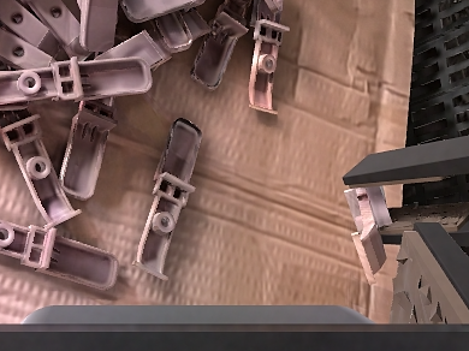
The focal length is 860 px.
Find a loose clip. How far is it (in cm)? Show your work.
Pixel: (63, 257)
Opposite edges: (24, 264), (37, 226)
Span in pixels = √((37 − 24)² + (264 − 226)²) = 40 px
Real span ≈ 2.1 cm
Depth = focal length × real span / span in pixels = 860 × 2.1 / 40 = 45.1 cm
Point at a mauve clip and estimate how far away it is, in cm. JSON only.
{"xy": [366, 208], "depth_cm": 36.3}
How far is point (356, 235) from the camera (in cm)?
33.3
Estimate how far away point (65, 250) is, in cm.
45.3
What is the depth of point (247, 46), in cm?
55.6
